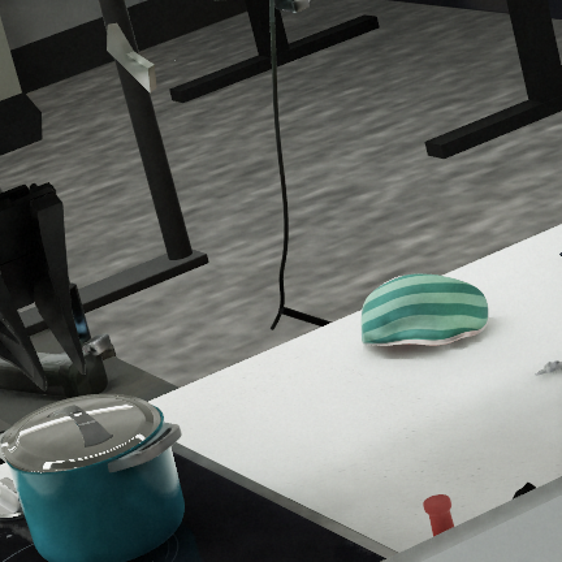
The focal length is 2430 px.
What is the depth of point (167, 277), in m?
2.685
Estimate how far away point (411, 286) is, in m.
1.889
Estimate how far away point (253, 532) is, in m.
1.652
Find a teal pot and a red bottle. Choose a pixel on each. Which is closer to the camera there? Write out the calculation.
Teal pot: pixel (76, 522), depth ≈ 164.2 cm
Red bottle: pixel (441, 510), depth ≈ 136.3 cm
Comparison: 136.3 < 164.2
Closer: red bottle
